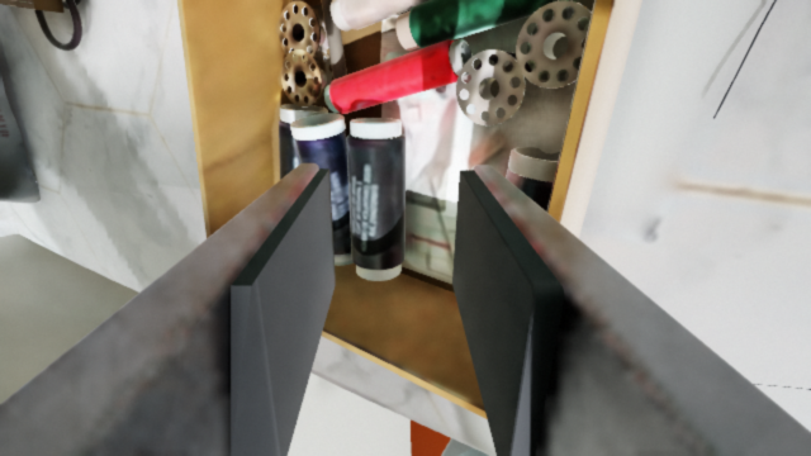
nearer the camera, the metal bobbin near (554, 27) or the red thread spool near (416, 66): the metal bobbin
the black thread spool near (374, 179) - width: 0.020 m
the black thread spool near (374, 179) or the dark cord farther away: the dark cord
